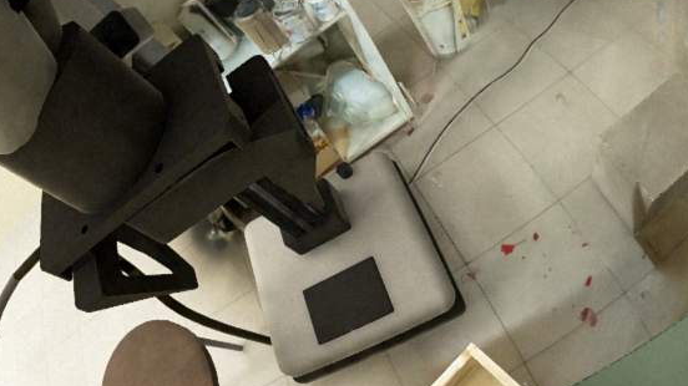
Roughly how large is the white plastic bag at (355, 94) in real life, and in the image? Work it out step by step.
Real size ≈ 21.5 cm
Edge pixels: (325, 83), (392, 108)
Size in pixels = √((392 - 325)² + (108 - 83)²) = 72 px
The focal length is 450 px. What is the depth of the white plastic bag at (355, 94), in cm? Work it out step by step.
Depth = focal length · real size / size in pixels = 450 · 21.5 / 72 = 134.4 cm
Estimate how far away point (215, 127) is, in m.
0.14
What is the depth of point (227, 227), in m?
1.50
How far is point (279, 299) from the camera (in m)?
1.15
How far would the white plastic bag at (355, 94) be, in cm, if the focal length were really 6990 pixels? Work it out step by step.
Depth = focal length · real size / size in pixels = 6990 · 21.5 / 72 = 2087.3 cm
